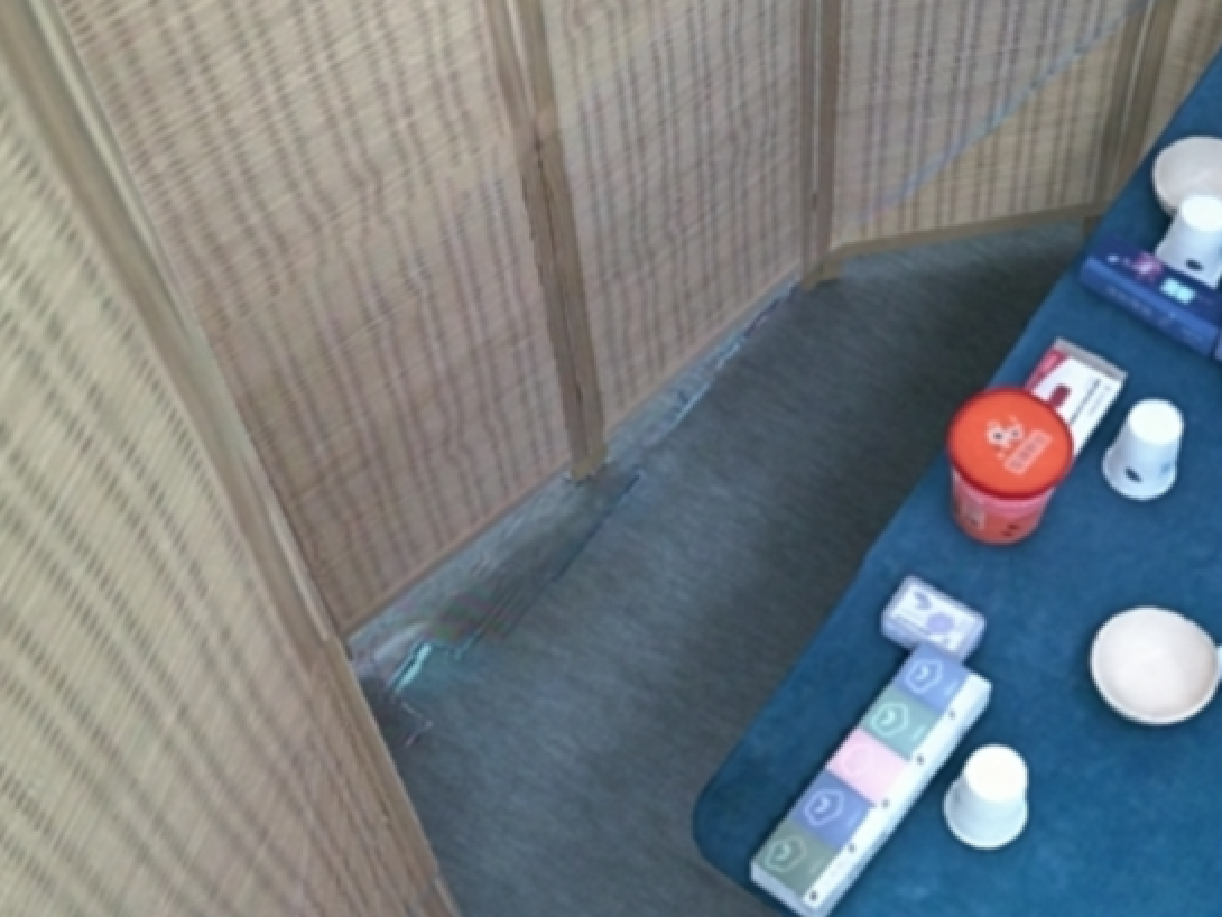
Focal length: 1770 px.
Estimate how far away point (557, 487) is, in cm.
268.6
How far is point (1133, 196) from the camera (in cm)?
199.6
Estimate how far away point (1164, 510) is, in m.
1.80
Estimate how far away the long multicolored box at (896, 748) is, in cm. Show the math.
Physical span ≈ 28.2 cm
Edges: (780, 900), (961, 664)
Span in pixels = √((961 - 780)² + (900 - 664)²) = 297 px
Depth = focal length × physical span / span in pixels = 1770 × 28.2 / 297 = 168.1 cm
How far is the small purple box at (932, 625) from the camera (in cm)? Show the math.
Physical span ≈ 9.4 cm
Edges: (890, 601), (974, 649)
Span in pixels = √((974 - 890)² + (649 - 601)²) = 97 px
Depth = focal length × physical span / span in pixels = 1770 × 9.4 / 97 = 171.5 cm
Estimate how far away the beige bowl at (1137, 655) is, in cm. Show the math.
Physical span ≈ 11.9 cm
Edges: (1091, 665), (1219, 665)
Span in pixels = 1219 - 1091 = 128 px
Depth = focal length × physical span / span in pixels = 1770 × 11.9 / 128 = 164.6 cm
